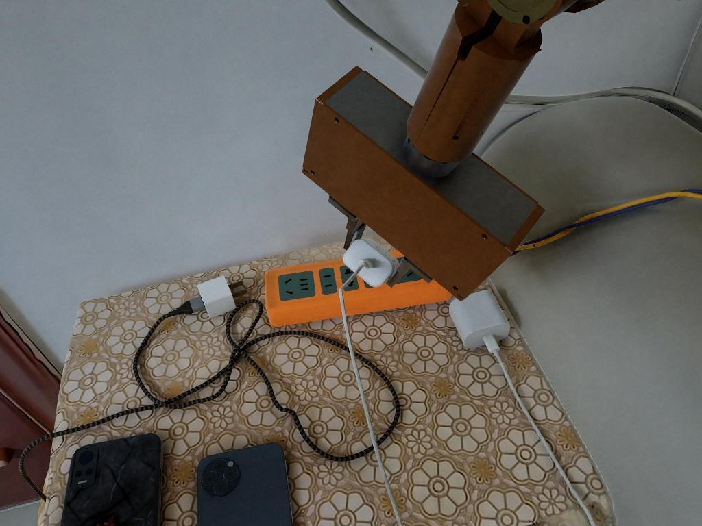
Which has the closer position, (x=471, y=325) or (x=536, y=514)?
(x=536, y=514)

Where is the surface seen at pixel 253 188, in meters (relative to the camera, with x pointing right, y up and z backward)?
(-0.101, 0.077, -0.571)

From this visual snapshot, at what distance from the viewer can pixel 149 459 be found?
45.4 centimetres

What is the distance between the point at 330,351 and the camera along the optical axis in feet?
1.738

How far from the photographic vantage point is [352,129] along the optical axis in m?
0.344

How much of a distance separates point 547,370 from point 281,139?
33.0 cm

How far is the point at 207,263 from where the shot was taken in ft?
2.069

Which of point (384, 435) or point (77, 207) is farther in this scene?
point (77, 207)

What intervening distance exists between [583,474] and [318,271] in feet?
0.976

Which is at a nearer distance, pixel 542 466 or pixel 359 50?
pixel 542 466

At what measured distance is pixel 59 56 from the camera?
0.433 metres

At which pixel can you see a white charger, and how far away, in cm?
[373, 267], 46.6 cm

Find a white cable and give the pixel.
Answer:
(550,453)

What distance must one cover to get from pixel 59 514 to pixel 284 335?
23.7cm

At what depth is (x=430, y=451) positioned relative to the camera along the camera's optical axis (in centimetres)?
45.7

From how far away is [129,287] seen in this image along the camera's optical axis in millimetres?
628

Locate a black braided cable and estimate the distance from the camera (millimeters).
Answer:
(40, 494), 533 millimeters

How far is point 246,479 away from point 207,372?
118 mm

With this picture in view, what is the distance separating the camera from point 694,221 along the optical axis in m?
0.424

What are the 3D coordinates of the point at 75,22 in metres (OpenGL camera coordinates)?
(-0.209, 0.183, -0.418)
